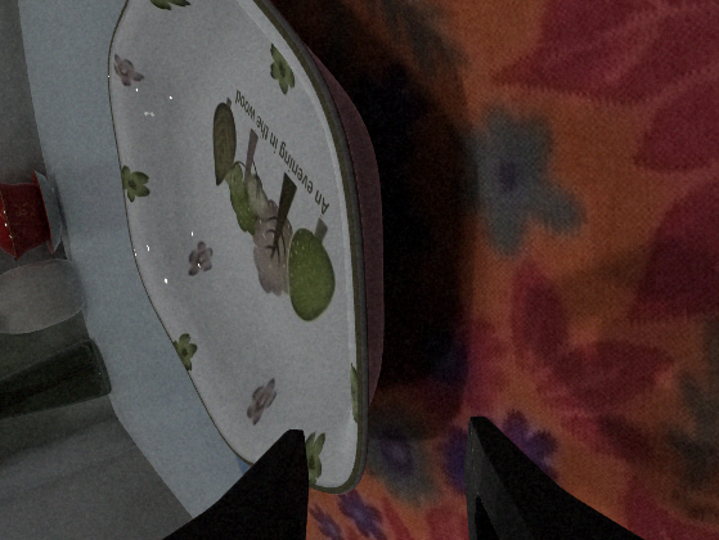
> Checking: how far is the green glass vase @ <8, 394> from my camera right now (mm)?
Around 725 mm.
> Checking: how far is the white vase @ <22, 287> from my camera right now (mm)?
Around 728 mm.
> Checking: how far is the white hexagonal plate @ <295, 338> from my camera right now (mm)?
Around 236 mm.
> Checking: how far is the spot at pixel <606, 97> from my camera right now (mm)?
Around 109 mm.
> Checking: how far is the spot at pixel <670, 419> from my camera right now (mm)?
Around 118 mm.
> Checking: how far is the spot at pixel <686, 237> from my camera right now (mm)?
Around 105 mm.
